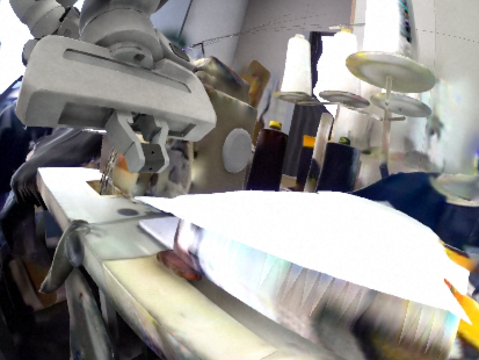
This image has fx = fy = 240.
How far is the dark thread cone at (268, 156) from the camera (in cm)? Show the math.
Actual span: about 7.1 cm
Edge pixels: (254, 154), (284, 160)
Span in pixels = sqrt((284 - 254)^2 + (160 - 154)^2) = 31 px
Depth = focal length * actual span / span in pixels = 240 * 7.1 / 31 = 55.0 cm
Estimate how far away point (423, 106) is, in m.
0.343
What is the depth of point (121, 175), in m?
0.374
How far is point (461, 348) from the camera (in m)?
0.088
